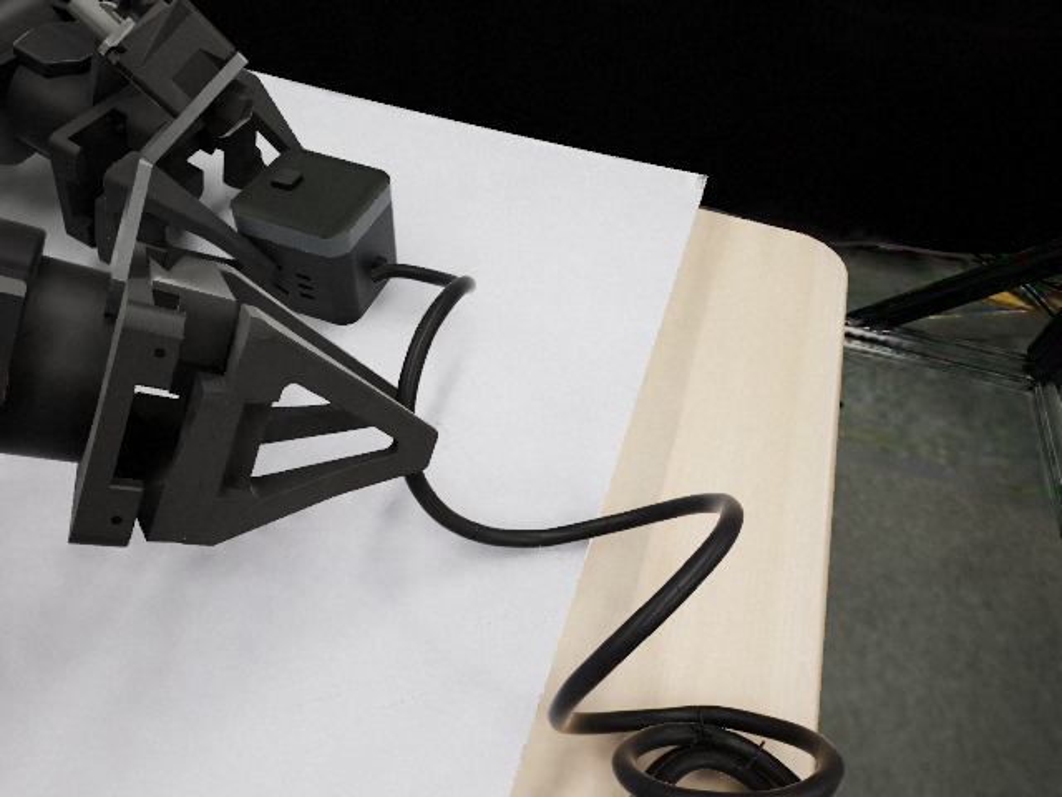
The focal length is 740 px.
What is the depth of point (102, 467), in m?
0.180
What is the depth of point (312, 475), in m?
0.229
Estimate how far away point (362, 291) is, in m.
0.373
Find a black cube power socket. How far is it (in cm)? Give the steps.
Pixel: (314, 201)
Edge pixels: (230, 212), (396, 257)
Apparent span = √((396 - 230)² + (257 - 212)²) = 172 px
Real span ≈ 8.5 cm
Depth = focal length · real span / apparent span = 740 · 8.5 / 172 = 36.6 cm
